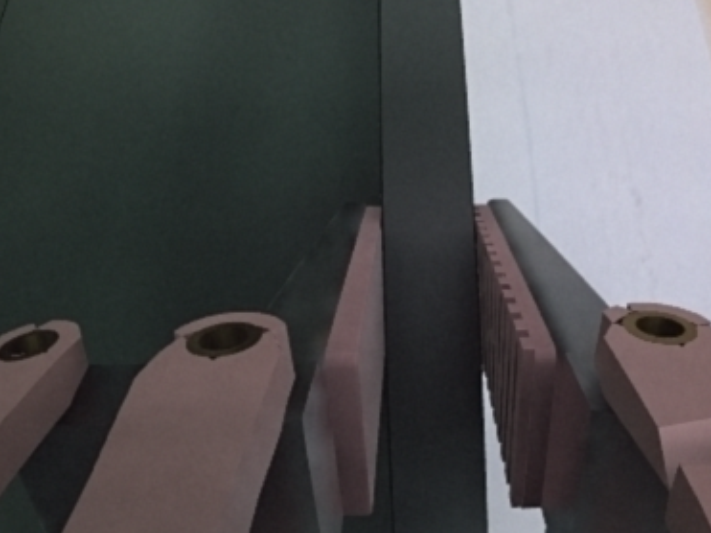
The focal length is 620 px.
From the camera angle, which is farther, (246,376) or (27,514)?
(27,514)

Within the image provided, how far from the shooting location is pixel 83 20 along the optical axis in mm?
151

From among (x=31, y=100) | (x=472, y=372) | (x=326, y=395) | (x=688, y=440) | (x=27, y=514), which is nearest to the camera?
(x=688, y=440)

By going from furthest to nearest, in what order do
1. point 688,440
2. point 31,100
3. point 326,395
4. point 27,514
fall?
1. point 31,100
2. point 27,514
3. point 326,395
4. point 688,440

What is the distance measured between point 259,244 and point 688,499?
4.51 inches

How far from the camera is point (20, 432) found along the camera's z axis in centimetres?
3.8

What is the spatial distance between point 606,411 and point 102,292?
0.120m

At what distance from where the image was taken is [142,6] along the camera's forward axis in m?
0.150

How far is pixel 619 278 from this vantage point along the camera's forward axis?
0.279 meters

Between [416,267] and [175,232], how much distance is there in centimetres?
6.5

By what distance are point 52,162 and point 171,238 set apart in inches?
1.62

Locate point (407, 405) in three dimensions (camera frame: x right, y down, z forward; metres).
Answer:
(0.008, 0.020, 0.089)

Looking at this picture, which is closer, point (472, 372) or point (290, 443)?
point (290, 443)

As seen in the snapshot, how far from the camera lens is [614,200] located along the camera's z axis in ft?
0.943

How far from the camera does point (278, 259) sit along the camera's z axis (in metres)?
0.132

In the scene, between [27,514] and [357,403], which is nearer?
[357,403]

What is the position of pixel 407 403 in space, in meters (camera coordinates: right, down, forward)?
(0.008, 0.020, 0.089)

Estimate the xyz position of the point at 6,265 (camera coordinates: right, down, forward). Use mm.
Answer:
(-86, -2, 136)

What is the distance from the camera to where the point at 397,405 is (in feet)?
0.291

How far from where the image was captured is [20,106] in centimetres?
14.6

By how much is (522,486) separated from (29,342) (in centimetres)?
5.0

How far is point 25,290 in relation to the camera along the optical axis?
0.441 feet
